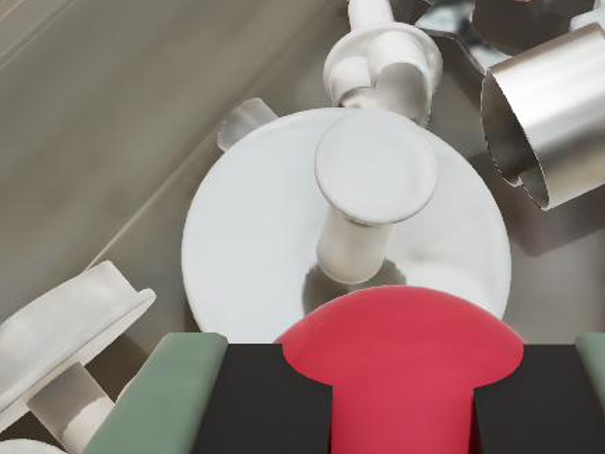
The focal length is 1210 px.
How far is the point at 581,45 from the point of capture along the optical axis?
20.1 cm

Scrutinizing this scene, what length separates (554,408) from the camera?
73 millimetres

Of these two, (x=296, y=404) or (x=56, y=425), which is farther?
(x=56, y=425)

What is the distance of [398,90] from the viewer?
0.217 metres

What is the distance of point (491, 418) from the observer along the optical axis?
7.2 centimetres

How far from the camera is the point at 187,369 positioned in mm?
78

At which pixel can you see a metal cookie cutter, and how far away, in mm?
(545, 112), 197 mm

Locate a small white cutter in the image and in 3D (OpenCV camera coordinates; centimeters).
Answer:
(401,69), at (1.8, -2.8, 21.4)

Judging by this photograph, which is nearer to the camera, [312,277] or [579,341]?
[579,341]

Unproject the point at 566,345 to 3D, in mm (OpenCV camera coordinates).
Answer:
(18, 8, 82)

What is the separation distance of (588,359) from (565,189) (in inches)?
4.85

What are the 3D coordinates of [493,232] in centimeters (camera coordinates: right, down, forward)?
(3.2, 0.1, 20.2)

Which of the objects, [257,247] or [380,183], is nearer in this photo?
[380,183]

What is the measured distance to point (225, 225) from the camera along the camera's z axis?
0.199 m

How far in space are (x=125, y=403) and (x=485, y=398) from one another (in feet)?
0.072

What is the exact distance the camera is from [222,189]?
0.661 feet

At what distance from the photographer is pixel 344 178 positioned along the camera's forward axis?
0.166 meters

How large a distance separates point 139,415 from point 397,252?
131mm

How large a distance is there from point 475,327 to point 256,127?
0.138 meters
